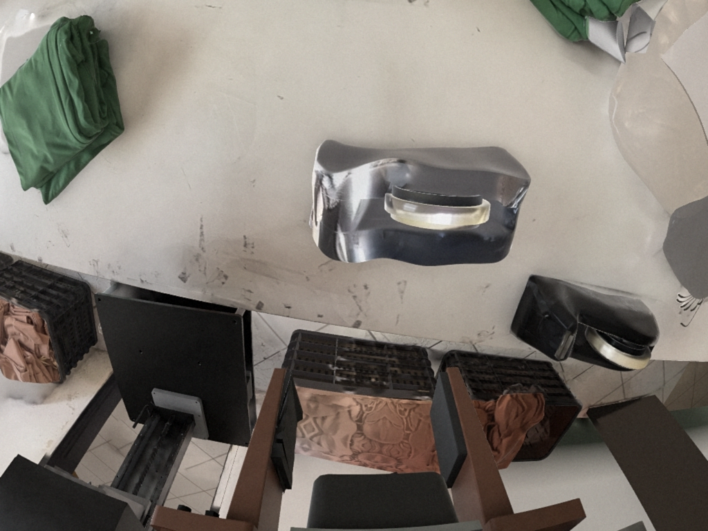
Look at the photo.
Determine whether the surface at (619,321) or the black crate located at (73,330) is closer to the camera. the surface at (619,321)
Please compute the straight-line distance between the office supply located at (422,216) and the surface at (476,408). Measure in millimetres. 1021 mm
Less than 200 mm from the camera: is that where the black tape dispenser located at (551,303) is? no
Work out how far the folded green garment located at (46,106) is from the camera's viewpoint. Measure in millimetres. 255 mm
